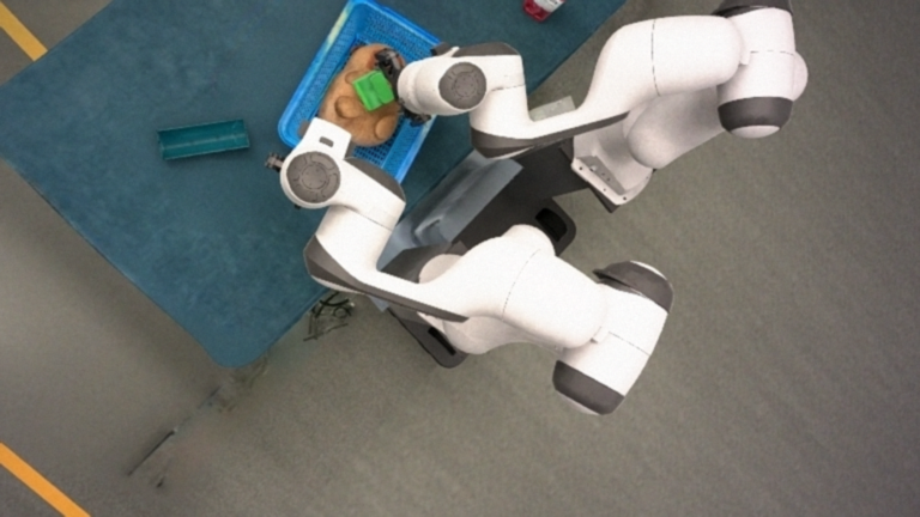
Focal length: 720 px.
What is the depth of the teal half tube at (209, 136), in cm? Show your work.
True size ≈ 17.2 cm
Opposite edges: (159, 145), (246, 131)
Size in the image = √((246 - 159)² + (145 - 131)²) = 88 px
Depth = focal length · true size / size in the image = 720 · 17.2 / 88 = 140.7 cm
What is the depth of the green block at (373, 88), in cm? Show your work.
True size ≈ 6.7 cm
Opposite edges: (365, 74), (382, 104)
Size in the image = √((382 - 365)² + (104 - 74)²) = 34 px
Depth = focal length · true size / size in the image = 720 · 6.7 / 34 = 141.9 cm
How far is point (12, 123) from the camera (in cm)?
136.8
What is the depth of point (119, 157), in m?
1.420
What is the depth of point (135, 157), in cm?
142.9
